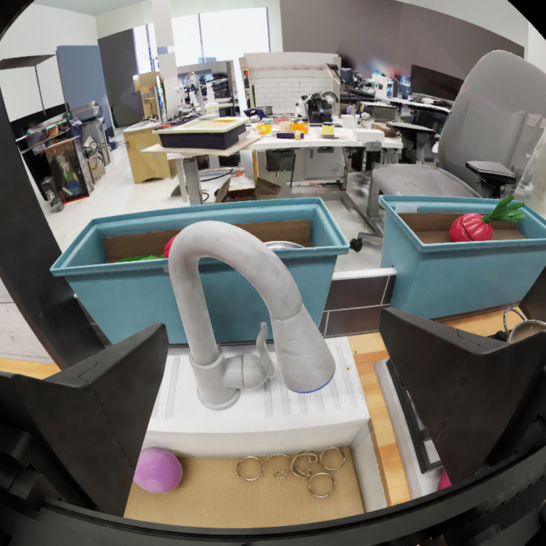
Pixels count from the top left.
**The teal planter box at (466, 265) is how far from the camera in mm? Just the number.**
241

**Which way is pixel (158, 279) from the fingertips, left or right, and how far in mm? Just the number. Use signs: + is right.**
-87

**The grey faucet at (225, 372): lateral and vertical shift needed to align the TCP in mm? Just the number. Count right and down as positive.**
(-33, 118)

